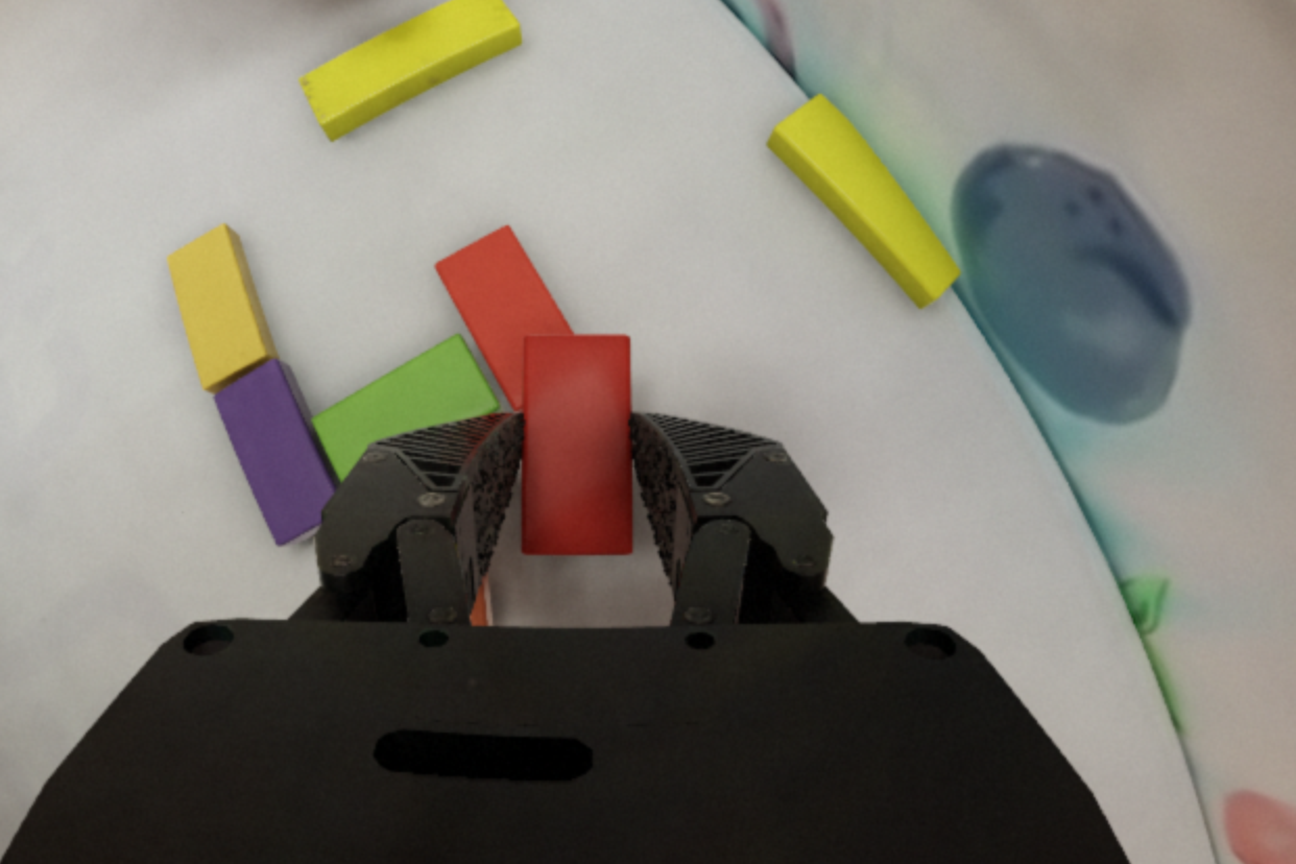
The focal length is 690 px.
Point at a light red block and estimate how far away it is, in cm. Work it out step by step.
Pixel: (491, 301)
Edge pixels: (474, 339), (552, 296)
Apparent size = √((552 − 474)² + (339 − 296)²) = 89 px
True size ≈ 3.0 cm
Depth = focal length × true size / apparent size = 690 × 3.0 / 89 = 23.3 cm
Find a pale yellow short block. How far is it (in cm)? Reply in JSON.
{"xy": [211, 280], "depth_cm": 23.5}
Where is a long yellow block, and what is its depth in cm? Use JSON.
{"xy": [387, 72], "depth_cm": 25.3}
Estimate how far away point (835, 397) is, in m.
0.242
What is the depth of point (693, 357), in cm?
24.5
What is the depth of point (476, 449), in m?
0.145
